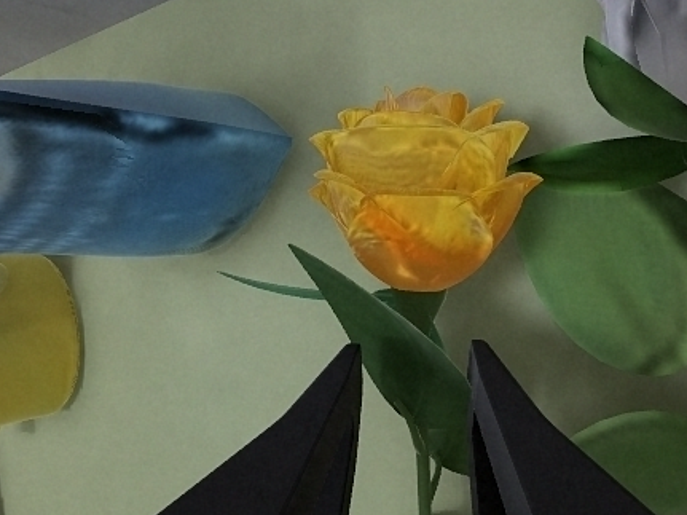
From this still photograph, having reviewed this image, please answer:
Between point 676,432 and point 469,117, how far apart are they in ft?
0.262

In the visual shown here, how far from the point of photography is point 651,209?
0.097m

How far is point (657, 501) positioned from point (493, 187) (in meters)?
0.082

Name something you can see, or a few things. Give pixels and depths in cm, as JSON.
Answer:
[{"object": "blue bag", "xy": [83, 158], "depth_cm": 14.2}, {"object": "yellow rose", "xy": [388, 165], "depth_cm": 10.1}]

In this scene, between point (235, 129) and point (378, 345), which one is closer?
point (378, 345)

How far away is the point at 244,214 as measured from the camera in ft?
0.637

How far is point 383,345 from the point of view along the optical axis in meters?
0.120

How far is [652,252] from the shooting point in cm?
9.9

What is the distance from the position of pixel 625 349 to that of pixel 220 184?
0.129 metres

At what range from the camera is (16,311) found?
0.280m

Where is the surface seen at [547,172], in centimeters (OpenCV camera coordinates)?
(4.4, -1.8, 10.6)

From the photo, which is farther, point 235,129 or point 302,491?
point 235,129

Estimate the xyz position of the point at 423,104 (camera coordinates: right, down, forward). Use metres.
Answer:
(0.017, -0.032, 0.108)

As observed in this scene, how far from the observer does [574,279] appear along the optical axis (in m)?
0.112

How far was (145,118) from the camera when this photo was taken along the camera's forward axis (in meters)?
0.141

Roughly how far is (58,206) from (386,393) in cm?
10.5

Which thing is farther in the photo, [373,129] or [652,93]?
[373,129]

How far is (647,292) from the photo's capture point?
0.333 ft
